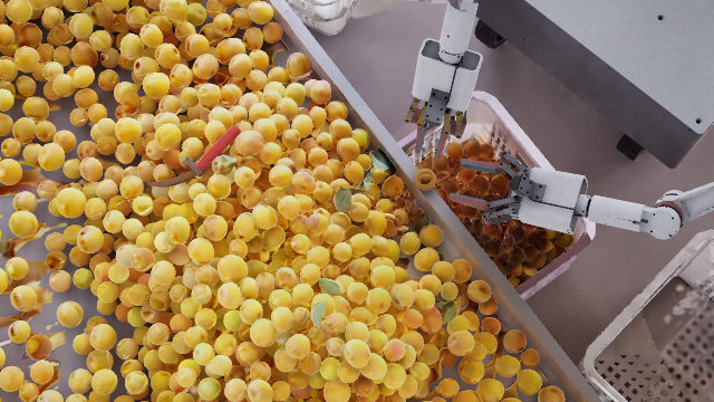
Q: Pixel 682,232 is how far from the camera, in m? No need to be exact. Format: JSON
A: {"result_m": 2.2}
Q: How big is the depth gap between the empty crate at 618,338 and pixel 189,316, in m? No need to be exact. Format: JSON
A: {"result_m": 0.4}
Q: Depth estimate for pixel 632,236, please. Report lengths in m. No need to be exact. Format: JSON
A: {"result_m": 2.2}
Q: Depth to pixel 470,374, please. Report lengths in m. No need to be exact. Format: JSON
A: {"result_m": 1.7}
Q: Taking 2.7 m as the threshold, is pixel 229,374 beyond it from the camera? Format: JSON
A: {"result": false}
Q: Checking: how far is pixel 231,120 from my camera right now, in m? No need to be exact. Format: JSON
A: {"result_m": 1.8}
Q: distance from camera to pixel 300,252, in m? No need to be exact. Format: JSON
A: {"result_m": 1.7}
